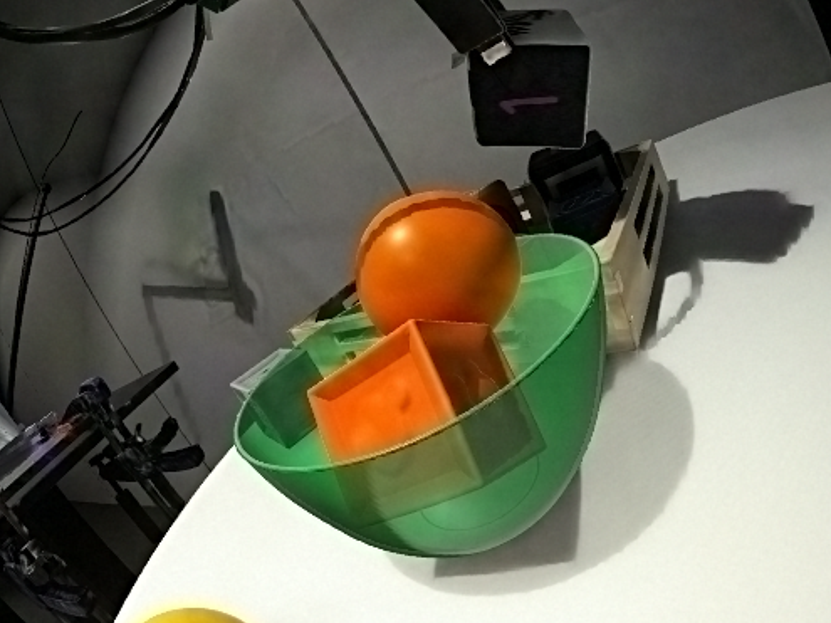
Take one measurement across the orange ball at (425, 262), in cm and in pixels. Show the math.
True size ≈ 6.8 cm
Opposite edges: (355, 266), (520, 258)
Size in pixels = sqrt((520 - 355)^2 + (266 - 258)^2) = 165 px
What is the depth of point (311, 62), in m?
0.899
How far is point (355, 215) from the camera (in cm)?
100.9
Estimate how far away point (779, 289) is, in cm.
16.5
